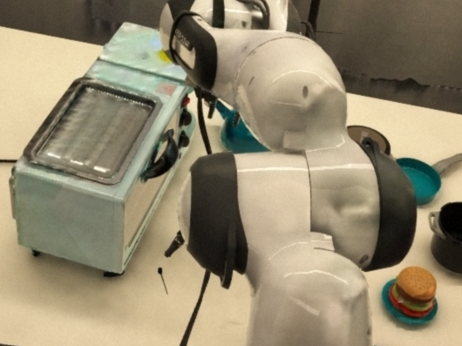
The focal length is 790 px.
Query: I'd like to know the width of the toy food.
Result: Measured across, the toy food comes to 0.07 meters.
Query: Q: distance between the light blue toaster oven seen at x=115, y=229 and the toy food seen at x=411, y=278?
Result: In the real scene, the light blue toaster oven seen at x=115, y=229 and the toy food seen at x=411, y=278 are separated by 0.50 meters, point to point.
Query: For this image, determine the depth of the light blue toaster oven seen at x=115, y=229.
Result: In camera coordinates, the light blue toaster oven seen at x=115, y=229 has a depth of 1.23 meters.
